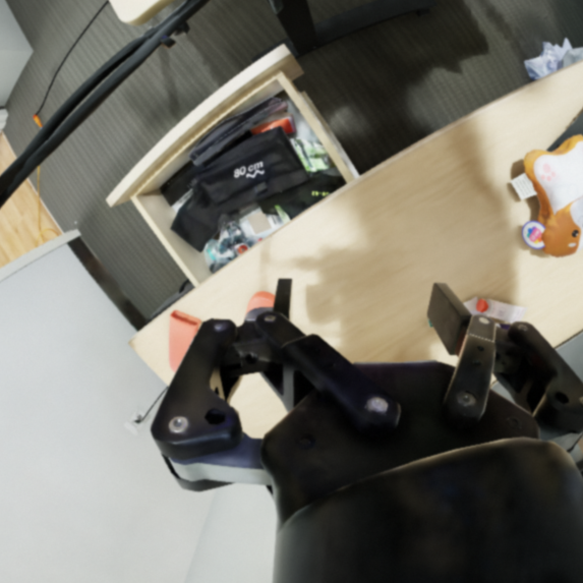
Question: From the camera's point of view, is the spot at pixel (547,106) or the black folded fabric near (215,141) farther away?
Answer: Farther: the black folded fabric near (215,141)

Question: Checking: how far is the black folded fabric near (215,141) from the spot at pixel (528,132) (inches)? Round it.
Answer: Straight line: 17 inches.

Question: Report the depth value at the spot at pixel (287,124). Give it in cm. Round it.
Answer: It's about 44 centimetres away.

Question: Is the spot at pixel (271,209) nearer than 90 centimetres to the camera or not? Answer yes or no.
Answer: Yes.

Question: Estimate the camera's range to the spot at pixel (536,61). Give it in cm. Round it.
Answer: Estimated at 65 centimetres.

